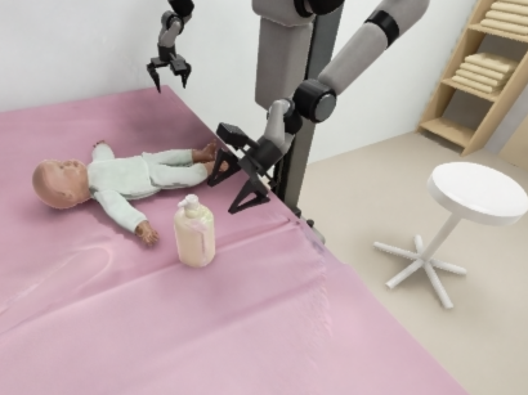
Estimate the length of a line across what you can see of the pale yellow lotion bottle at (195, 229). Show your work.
True span ≈ 7.5 cm
Edge pixels: (175, 231), (213, 229)
Span in the image = sqrt((213 - 175)^2 + (231 - 229)^2) = 38 px
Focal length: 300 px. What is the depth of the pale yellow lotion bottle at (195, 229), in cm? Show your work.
Depth = focal length * true span / span in the image = 300 * 7.5 / 38 = 59.2 cm
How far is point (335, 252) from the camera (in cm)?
167.8
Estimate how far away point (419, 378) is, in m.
0.516
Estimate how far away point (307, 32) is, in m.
0.873
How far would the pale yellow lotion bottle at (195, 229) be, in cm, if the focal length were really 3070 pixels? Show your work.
Depth = focal length * true span / span in the image = 3070 * 7.5 / 38 = 605.9 cm
